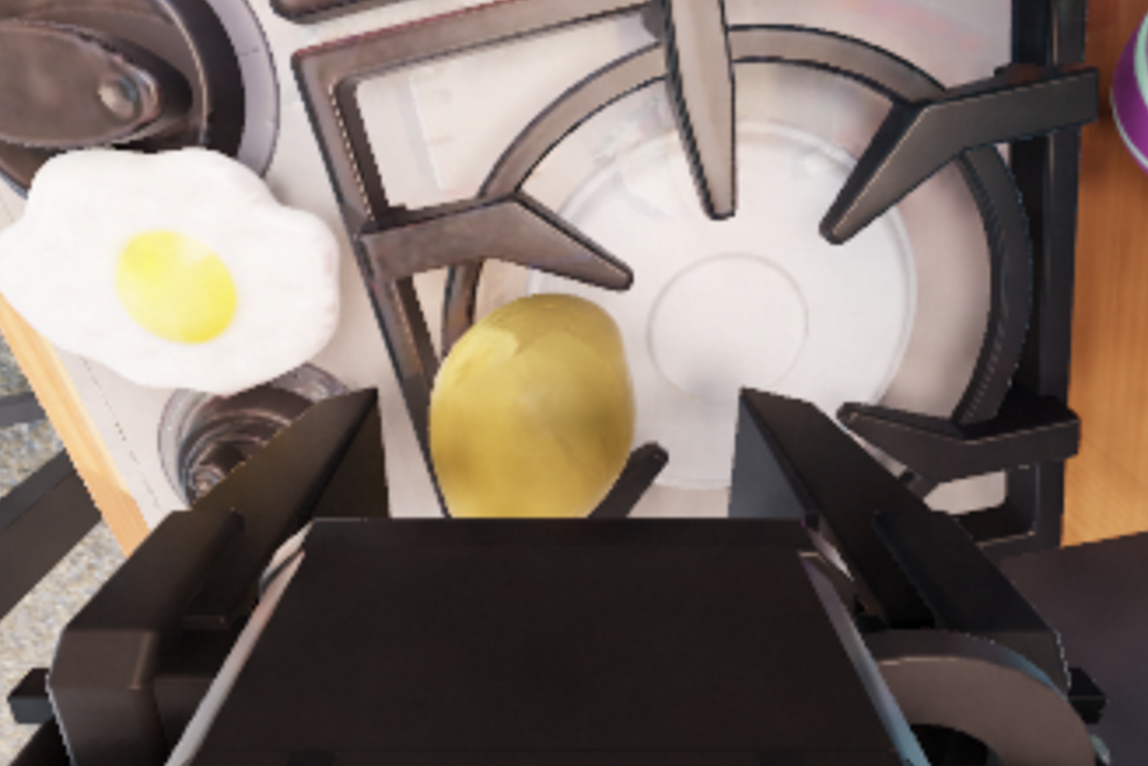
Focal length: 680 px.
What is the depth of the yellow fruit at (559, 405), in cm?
10.6
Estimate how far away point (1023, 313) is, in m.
0.128
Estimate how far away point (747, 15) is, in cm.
12.2
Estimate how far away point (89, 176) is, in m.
0.110
